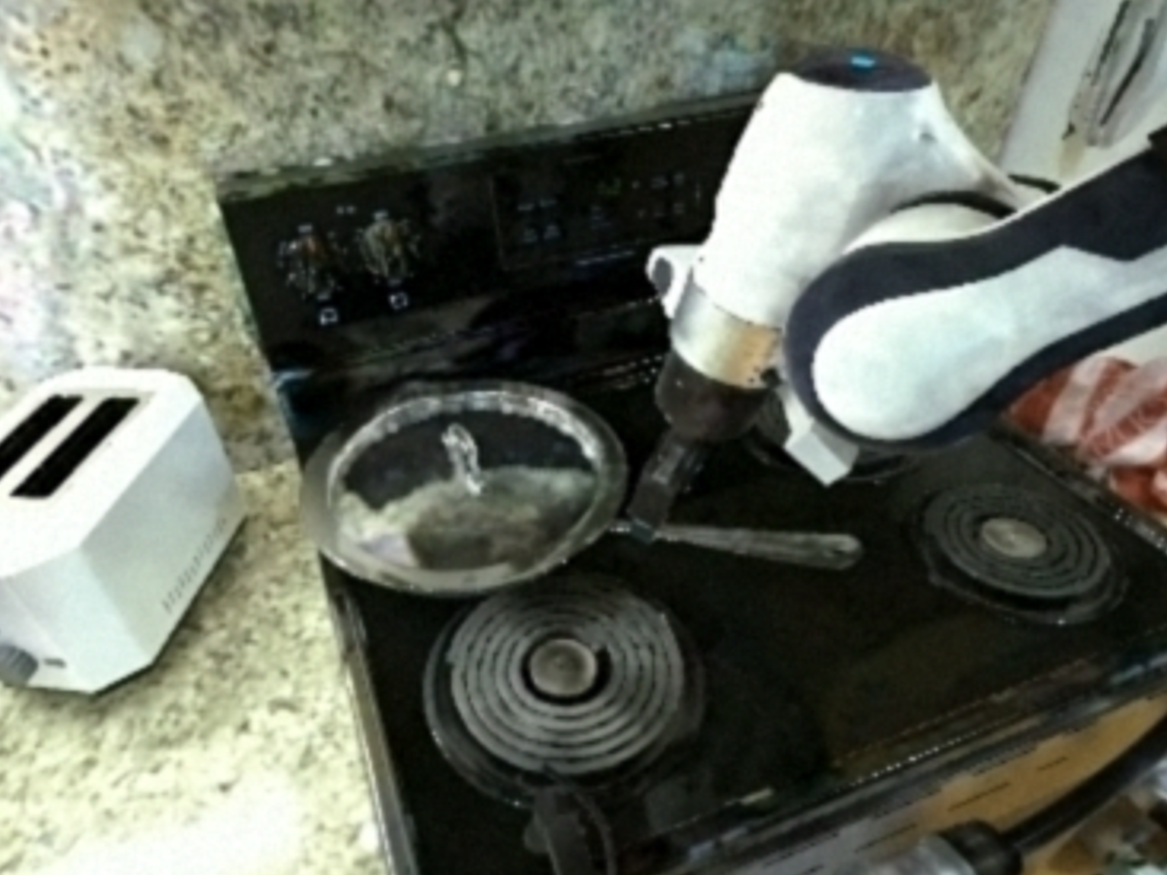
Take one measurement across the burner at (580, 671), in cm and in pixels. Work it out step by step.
True size: about 18.5 cm
Opposite edges: (456, 703), (677, 647)
Size in the image = sqrt((677 - 456)^2 + (703 - 647)^2) = 228 px
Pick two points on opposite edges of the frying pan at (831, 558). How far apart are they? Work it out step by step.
True size: about 14.9 cm
Opposite edges: (668, 540), (861, 553)
Size in the image = sqrt((861 - 668)^2 + (553 - 540)^2) = 193 px
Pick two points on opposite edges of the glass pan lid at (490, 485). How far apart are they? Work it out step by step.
True size: about 30.9 cm
Opposite edges: (302, 485), (626, 485)
Size in the image = 626 - 302 = 324 px
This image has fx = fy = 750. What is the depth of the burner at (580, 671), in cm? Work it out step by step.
Depth = focal length * true size / size in the image = 750 * 18.5 / 228 = 60.9 cm
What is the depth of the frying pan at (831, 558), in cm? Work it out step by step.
Depth = focal length * true size / size in the image = 750 * 14.9 / 193 = 57.9 cm
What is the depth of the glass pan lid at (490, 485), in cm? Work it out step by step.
Depth = focal length * true size / size in the image = 750 * 30.9 / 324 = 71.5 cm
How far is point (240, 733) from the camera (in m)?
0.664
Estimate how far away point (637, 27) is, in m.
0.783
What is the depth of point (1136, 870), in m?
0.542
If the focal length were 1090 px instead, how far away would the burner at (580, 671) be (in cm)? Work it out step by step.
Depth = focal length * true size / size in the image = 1090 * 18.5 / 228 = 88.4 cm
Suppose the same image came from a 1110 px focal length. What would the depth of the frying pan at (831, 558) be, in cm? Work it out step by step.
Depth = focal length * true size / size in the image = 1110 * 14.9 / 193 = 85.7 cm
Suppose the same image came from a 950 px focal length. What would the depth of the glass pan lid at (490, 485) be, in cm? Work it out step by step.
Depth = focal length * true size / size in the image = 950 * 30.9 / 324 = 90.6 cm
